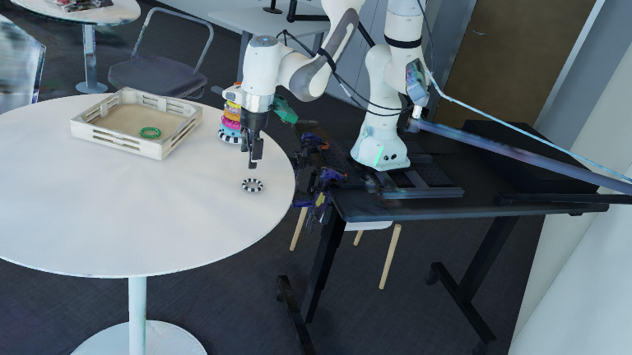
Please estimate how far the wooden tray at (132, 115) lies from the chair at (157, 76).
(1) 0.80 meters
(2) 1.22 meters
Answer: 2
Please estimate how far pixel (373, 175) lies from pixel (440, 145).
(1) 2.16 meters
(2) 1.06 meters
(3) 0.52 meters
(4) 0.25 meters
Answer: 3
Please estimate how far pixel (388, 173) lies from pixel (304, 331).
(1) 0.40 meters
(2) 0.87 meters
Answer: 2
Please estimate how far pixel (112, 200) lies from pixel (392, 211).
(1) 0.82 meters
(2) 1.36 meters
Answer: 1
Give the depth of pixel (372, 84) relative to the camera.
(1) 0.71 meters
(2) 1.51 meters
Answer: 2
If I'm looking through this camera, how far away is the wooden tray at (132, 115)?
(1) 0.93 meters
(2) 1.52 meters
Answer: 2
